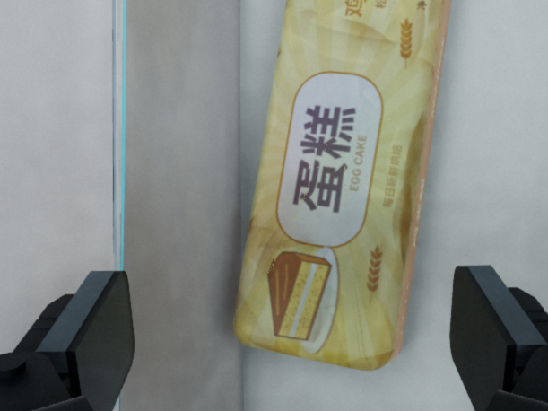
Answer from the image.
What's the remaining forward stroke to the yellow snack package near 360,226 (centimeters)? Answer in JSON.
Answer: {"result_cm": 9.9}
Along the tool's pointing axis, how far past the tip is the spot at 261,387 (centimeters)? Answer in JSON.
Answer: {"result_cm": 11.5}
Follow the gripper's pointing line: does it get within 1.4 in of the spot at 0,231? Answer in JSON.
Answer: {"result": false}
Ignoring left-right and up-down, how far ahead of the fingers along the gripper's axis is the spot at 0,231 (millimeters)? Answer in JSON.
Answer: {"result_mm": 38}
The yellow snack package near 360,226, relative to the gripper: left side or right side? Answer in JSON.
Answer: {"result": "right"}
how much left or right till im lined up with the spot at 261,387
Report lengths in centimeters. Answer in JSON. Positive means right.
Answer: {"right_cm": -1.2}
